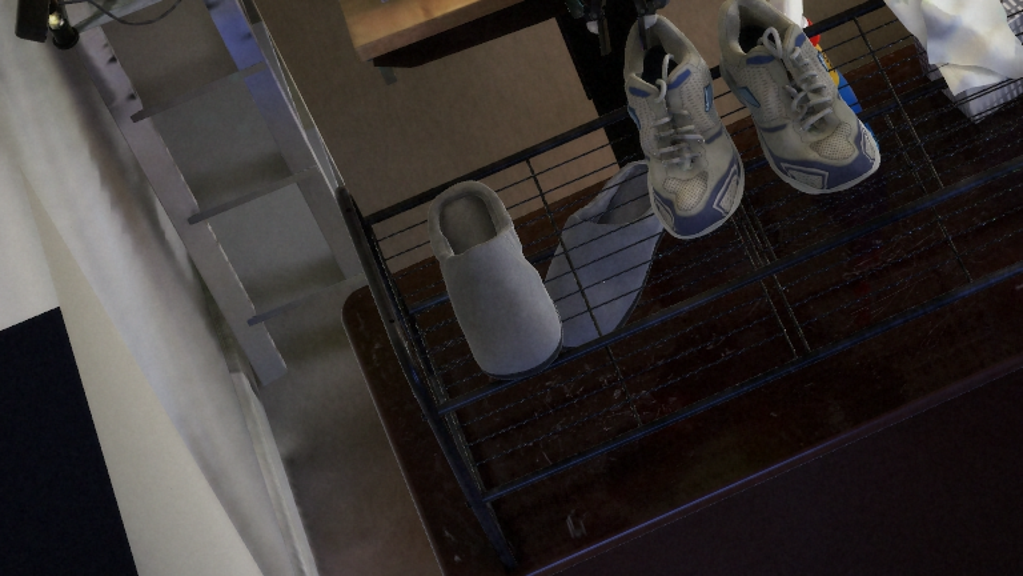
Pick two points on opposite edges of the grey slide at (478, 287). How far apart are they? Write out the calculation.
Physical size ≈ 9.3 cm
Edge pixels: (451, 301), (528, 262)
Size in the image = √((528 - 451)² + (301 - 262)²) = 86 px
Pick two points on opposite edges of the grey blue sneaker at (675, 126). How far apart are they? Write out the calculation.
Physical size ≈ 9.0 cm
Edge pixels: (639, 135), (718, 116)
Size in the image = √((718 - 639)² + (135 - 116)²) = 81 px
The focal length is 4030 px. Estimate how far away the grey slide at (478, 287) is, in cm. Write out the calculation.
Distance = focal length × physical size / size in the image = 4030 × 9.3 / 86 = 435.8 cm
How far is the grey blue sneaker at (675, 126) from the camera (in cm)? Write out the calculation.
Distance = focal length × physical size / size in the image = 4030 × 9.0 / 81 = 447.8 cm
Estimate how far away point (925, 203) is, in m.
4.319
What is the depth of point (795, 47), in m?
4.356
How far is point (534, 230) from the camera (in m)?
4.852
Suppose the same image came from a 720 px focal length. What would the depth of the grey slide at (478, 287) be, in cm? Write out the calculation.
Distance = focal length × physical size / size in the image = 720 × 9.3 / 86 = 77.9 cm
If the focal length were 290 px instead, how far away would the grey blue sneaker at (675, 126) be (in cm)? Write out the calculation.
Distance = focal length × physical size / size in the image = 290 × 9.0 / 81 = 32.2 cm
